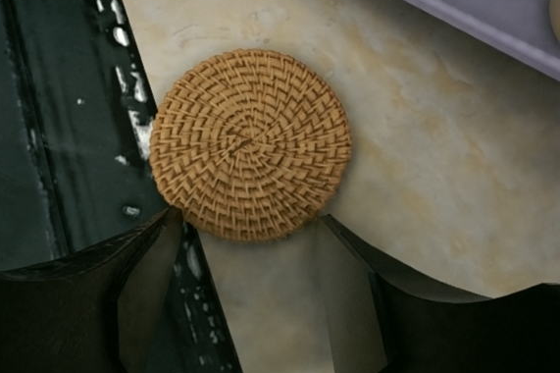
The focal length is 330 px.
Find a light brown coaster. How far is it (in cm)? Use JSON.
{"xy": [249, 179], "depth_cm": 15.6}
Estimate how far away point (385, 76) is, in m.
0.171
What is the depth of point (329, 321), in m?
0.122
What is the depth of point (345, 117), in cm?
16.0
